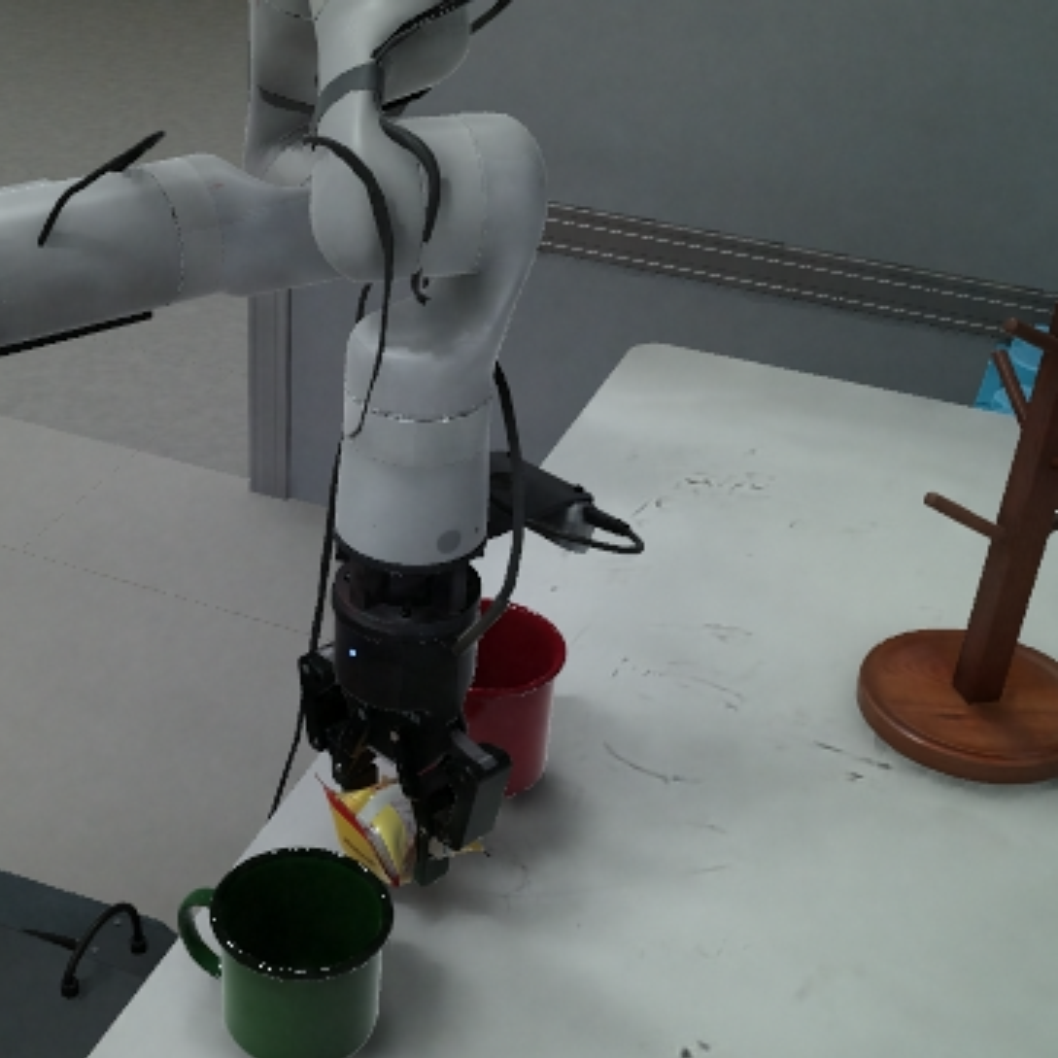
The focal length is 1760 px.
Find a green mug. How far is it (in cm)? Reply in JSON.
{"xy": [316, 989], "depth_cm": 85.0}
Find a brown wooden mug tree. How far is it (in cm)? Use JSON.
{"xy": [1004, 692], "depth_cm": 114.0}
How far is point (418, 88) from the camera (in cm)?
81.4
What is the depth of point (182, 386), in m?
2.743
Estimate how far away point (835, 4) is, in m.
1.825
